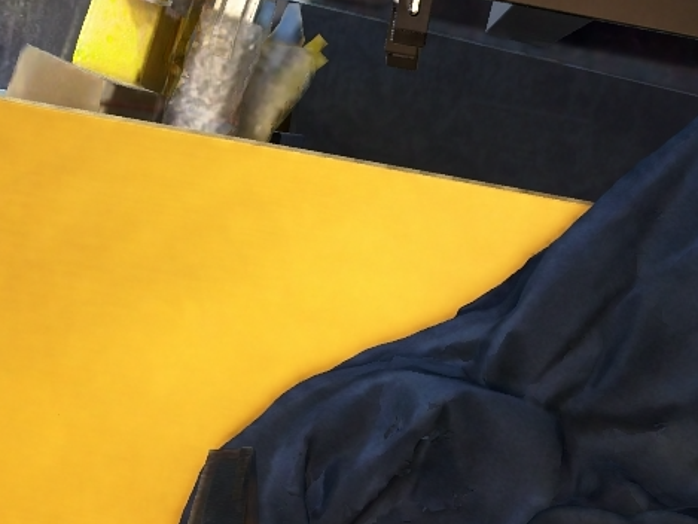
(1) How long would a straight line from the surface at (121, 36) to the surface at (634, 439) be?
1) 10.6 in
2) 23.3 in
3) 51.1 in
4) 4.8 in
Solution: 2
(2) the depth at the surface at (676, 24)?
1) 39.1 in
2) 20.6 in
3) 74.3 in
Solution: 2
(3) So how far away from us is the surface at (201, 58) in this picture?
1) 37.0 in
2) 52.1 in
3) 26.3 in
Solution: 1
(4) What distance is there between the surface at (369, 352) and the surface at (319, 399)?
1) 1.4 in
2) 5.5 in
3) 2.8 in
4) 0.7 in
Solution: 1
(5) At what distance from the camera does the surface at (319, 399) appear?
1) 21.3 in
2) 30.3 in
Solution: 1
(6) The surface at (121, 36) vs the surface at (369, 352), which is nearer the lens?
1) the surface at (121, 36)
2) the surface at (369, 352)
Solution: 2
